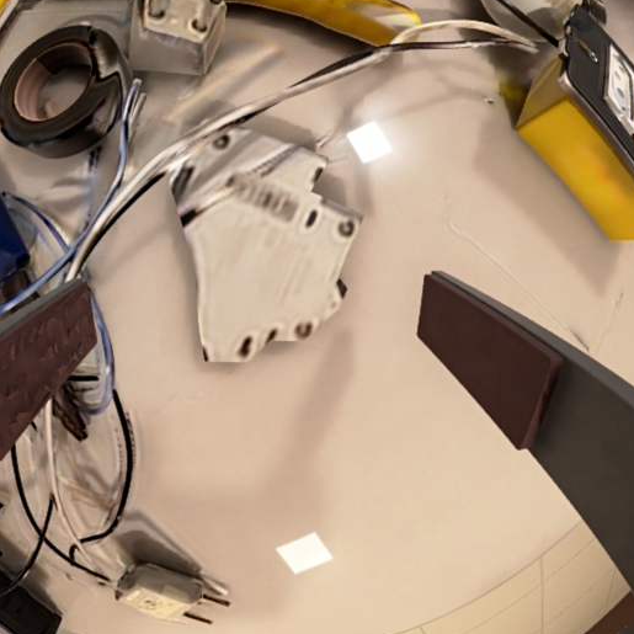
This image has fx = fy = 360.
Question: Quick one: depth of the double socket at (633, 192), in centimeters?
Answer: 12.5

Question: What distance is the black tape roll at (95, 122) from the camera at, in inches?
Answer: 4.3

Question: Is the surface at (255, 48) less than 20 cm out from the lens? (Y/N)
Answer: Y

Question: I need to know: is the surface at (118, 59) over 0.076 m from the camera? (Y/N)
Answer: Y

